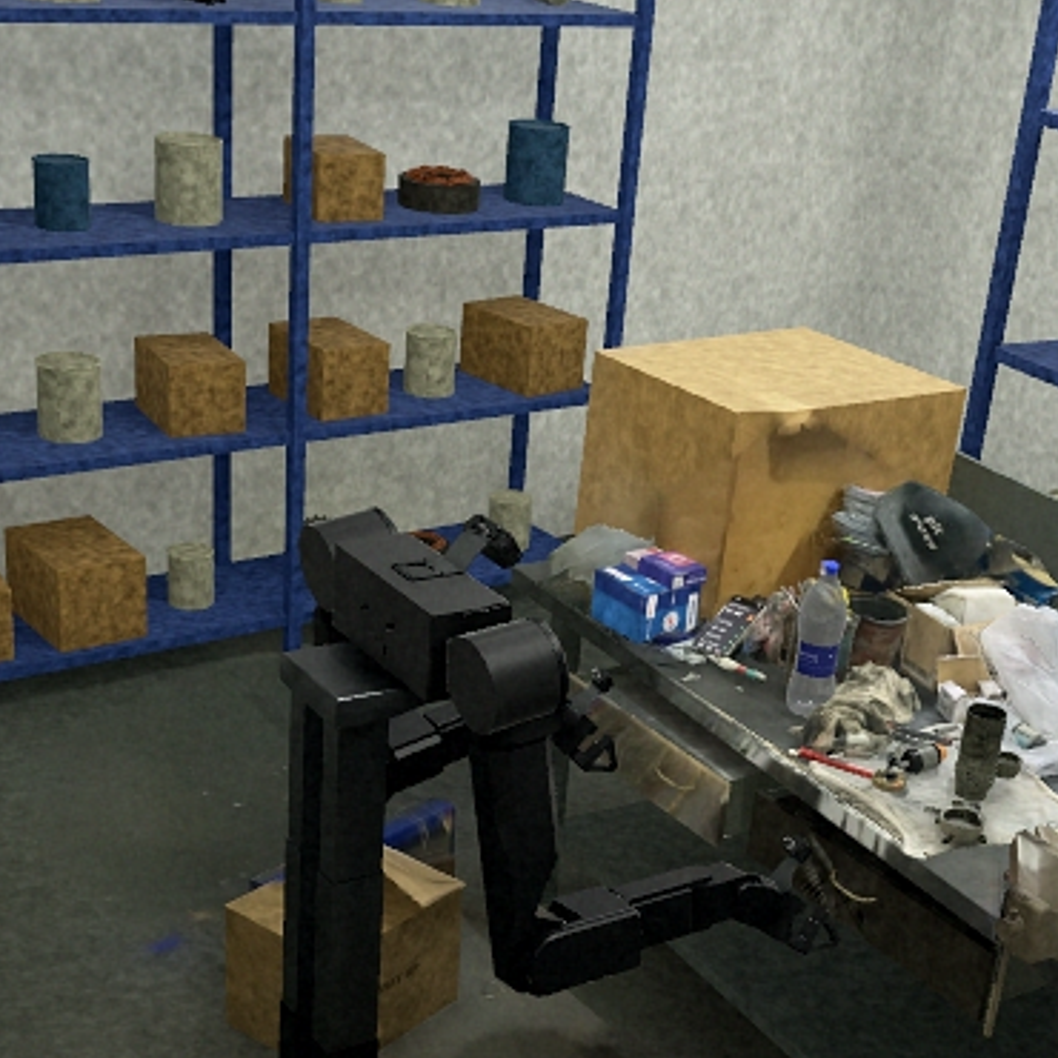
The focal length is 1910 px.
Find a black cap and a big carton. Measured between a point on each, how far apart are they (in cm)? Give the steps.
Black cap: pixel (933, 536), depth ≈ 343.7 cm
Big carton: pixel (716, 458), depth ≈ 343.7 cm
Offset across the image ≈ 41.4 cm
Depth offset = 343.7 − 343.7 = 0.0 cm
Straight-line distance = √(offset across the image² + depth offset²) = √(41.4² + 0.0²) = 41.4 cm
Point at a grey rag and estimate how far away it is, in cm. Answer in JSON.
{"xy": [864, 704], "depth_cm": 319.7}
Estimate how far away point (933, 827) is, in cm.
294.1
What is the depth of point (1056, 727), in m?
3.18
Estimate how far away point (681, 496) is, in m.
3.53
